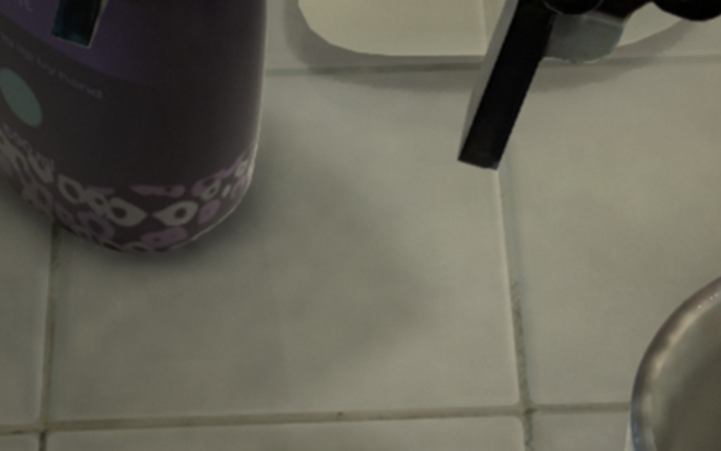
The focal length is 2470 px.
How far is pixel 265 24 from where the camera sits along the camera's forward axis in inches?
21.74

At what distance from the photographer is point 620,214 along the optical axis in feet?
1.996

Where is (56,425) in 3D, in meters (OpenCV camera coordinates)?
(-0.070, 0.046, 0.569)

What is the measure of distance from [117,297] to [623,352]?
0.399 ft

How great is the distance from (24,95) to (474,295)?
11.7 centimetres

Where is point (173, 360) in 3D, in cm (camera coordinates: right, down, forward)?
(-4.4, 3.2, 58.0)

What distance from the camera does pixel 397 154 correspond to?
24.52 inches

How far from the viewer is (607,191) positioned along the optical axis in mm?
614

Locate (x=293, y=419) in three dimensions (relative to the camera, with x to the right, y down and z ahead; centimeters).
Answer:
(-1.6, 4.5, 56.9)

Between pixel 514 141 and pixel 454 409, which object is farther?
pixel 514 141

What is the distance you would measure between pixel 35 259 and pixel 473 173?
11.1 cm

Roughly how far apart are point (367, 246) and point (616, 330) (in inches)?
2.54

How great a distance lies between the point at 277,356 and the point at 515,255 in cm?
6.5

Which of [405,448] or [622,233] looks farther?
[622,233]

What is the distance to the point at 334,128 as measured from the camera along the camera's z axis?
62.9 centimetres

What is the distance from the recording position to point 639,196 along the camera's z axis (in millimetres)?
612

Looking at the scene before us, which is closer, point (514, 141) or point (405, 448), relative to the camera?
point (405, 448)

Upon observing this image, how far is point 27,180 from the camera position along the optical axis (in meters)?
0.606

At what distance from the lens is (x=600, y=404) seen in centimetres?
57.1

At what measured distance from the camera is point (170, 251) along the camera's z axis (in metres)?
0.603

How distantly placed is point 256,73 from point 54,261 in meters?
0.079
